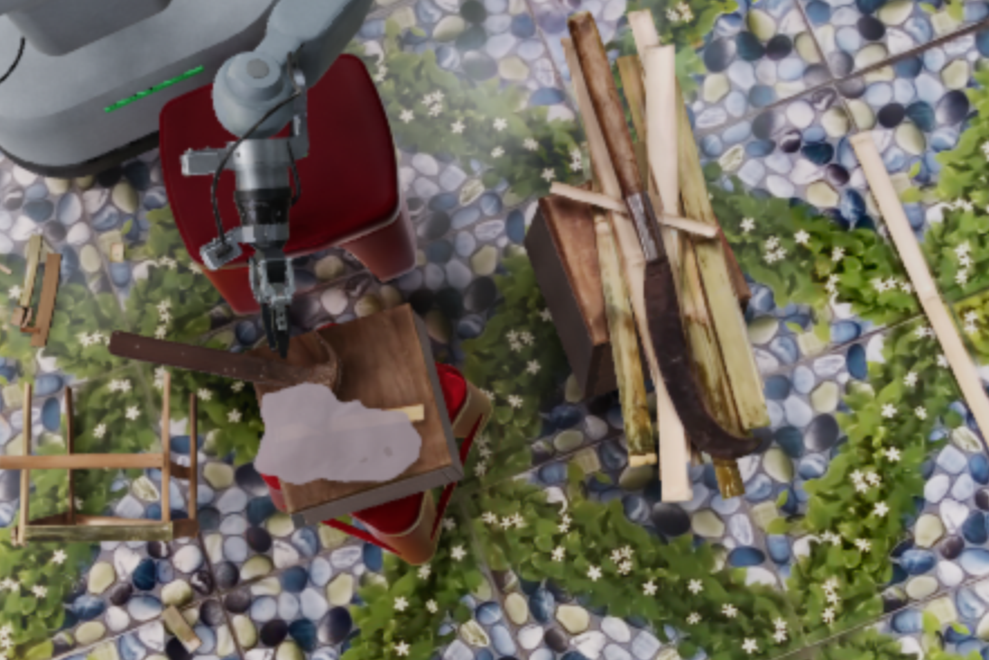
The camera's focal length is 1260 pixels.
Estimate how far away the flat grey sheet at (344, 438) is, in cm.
156.9
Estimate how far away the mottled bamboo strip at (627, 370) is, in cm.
175.1
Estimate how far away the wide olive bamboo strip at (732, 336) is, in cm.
172.9
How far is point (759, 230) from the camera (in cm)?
200.8
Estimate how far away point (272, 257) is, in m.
1.47
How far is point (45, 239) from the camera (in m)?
2.10
